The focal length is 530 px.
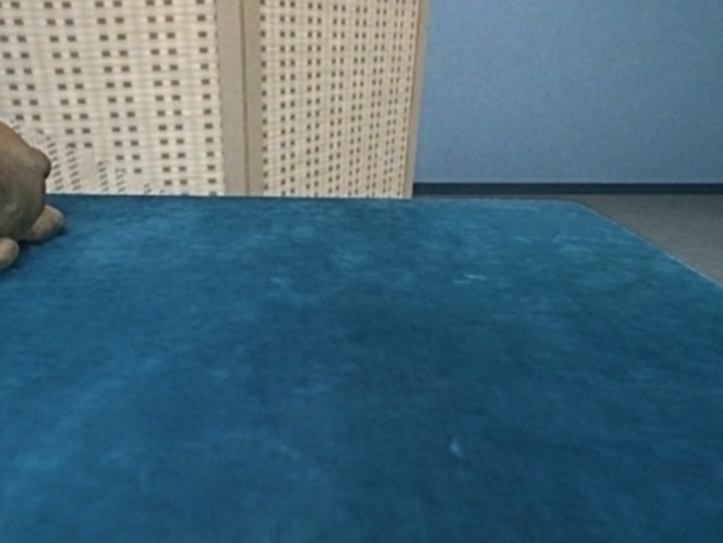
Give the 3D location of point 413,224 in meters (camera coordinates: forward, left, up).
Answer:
(0.533, -0.045, 0.046)

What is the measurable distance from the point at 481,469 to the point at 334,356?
0.339 feet

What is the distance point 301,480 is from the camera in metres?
0.215

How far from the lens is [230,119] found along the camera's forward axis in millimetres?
696

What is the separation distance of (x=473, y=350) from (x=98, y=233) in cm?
35.4

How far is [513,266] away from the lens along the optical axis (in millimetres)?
444

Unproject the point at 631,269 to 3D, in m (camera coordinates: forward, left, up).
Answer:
(0.452, -0.207, 0.002)

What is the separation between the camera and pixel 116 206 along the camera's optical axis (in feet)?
1.789

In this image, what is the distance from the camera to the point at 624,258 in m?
0.475

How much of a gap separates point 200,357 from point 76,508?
0.111 metres

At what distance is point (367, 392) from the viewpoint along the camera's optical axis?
27.4 centimetres

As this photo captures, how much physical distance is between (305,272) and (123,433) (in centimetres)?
20.5

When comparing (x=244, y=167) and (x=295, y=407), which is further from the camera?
(x=244, y=167)

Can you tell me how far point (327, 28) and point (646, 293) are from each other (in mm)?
610

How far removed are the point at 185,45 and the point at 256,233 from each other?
330 millimetres

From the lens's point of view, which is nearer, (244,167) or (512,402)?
(512,402)

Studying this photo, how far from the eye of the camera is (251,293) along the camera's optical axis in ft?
1.216

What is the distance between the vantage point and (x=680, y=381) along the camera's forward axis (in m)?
0.306

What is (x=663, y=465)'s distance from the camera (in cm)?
24.5

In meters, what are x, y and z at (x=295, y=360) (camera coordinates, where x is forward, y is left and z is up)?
(0.296, 0.040, -0.050)
